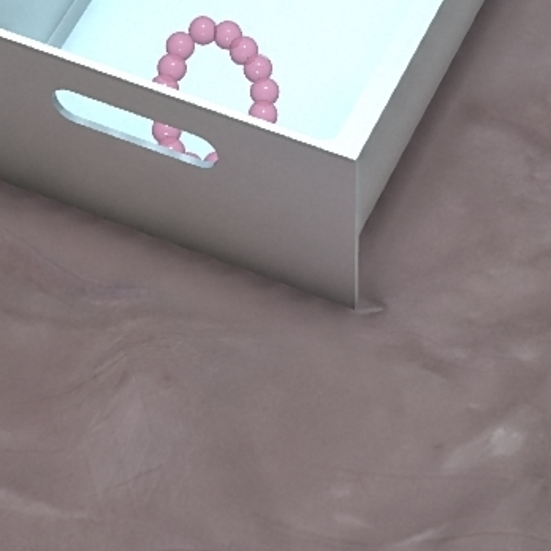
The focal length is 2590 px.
distance camera to the pink bead bracelet located at x=239, y=49 = 106.9 centimetres
depth of the surface at x=230, y=504 = 95.6 centimetres
the surface at x=176, y=178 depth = 99.7 centimetres
camera depth of the surface at x=415, y=499 = 96.2 centimetres
the surface at x=456, y=304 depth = 101.2 centimetres
range to the surface at x=106, y=515 = 95.2 centimetres
